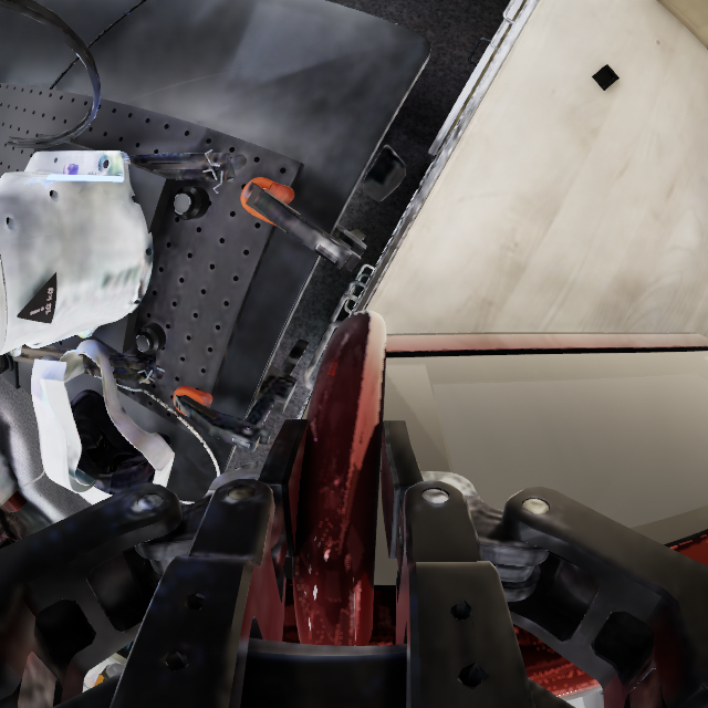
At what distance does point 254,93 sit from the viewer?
25.3 centimetres

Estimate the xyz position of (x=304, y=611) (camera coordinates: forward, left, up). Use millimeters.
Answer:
(68, 11, -58)

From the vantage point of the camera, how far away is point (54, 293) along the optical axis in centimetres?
18.2

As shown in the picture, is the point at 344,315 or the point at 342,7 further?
the point at 344,315

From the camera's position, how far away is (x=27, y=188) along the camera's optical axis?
0.17 meters

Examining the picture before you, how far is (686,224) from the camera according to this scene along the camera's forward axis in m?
0.25

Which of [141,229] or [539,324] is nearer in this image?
[141,229]

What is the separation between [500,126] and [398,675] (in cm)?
34.7

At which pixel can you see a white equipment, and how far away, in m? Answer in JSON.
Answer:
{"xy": [85, 451], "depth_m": 0.339}

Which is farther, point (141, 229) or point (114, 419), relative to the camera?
point (114, 419)

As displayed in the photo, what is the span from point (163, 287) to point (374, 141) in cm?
23.3

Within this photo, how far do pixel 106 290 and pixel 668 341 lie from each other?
0.48 meters

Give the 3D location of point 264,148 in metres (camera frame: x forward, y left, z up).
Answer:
(0.261, 0.073, 0.168)

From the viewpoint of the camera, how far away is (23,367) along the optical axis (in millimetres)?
393

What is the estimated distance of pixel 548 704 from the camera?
23 millimetres

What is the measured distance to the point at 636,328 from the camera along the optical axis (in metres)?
0.30

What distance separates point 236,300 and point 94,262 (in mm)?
130

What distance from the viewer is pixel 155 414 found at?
38.5cm
